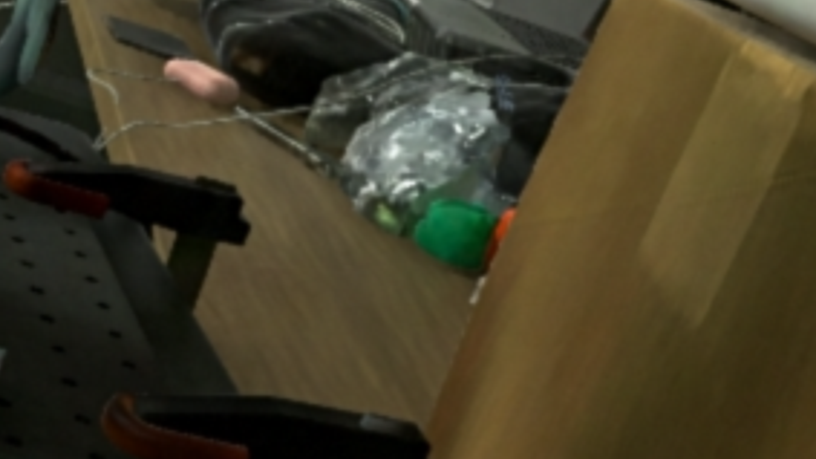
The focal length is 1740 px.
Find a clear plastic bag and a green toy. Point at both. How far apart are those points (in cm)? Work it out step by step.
Clear plastic bag: pixel (413, 151), depth ≈ 130.6 cm
Green toy: pixel (457, 223), depth ≈ 123.0 cm
Offset in the image plane ≈ 6.3 cm
Depth offset = 130.6 − 123.0 = 7.6 cm
Total distance = √(offset in the image plane² + depth offset²) = √(6.3² + 7.6²) = 9.9 cm
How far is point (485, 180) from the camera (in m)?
1.30
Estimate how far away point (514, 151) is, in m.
1.29
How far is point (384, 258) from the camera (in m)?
1.22
